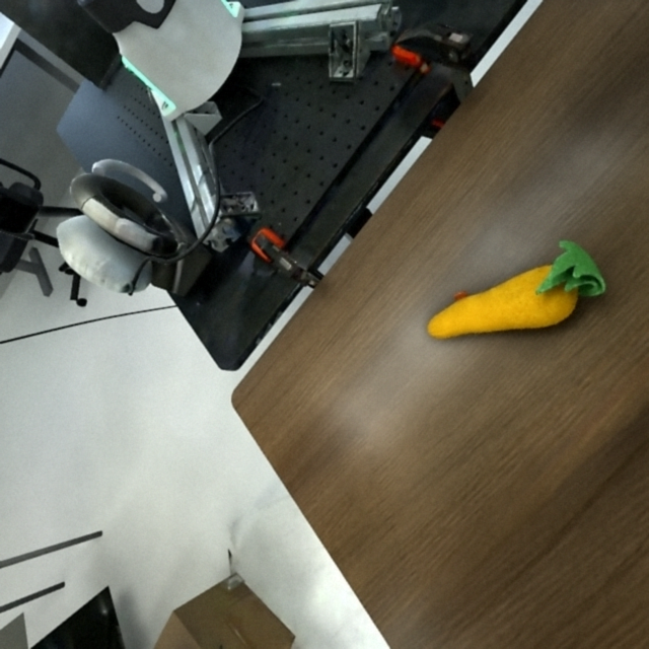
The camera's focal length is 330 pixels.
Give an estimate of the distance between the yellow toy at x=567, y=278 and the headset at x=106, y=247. 0.438 meters
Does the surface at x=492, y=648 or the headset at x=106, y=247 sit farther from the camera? the headset at x=106, y=247
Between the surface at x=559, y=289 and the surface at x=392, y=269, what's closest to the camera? the surface at x=559, y=289
